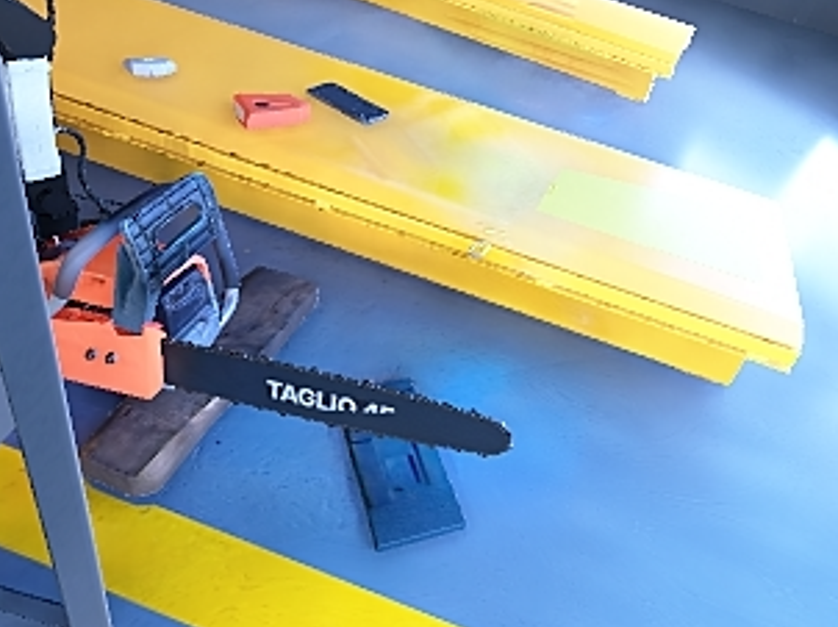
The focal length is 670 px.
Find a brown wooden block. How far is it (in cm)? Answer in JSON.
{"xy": [120, 453], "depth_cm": 82.7}
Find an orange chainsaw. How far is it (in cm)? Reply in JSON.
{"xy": [176, 328], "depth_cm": 86.9}
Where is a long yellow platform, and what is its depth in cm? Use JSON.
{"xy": [697, 237], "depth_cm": 125.8}
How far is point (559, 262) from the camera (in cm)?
112.0
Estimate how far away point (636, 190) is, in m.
1.356
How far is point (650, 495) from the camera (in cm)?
100.1
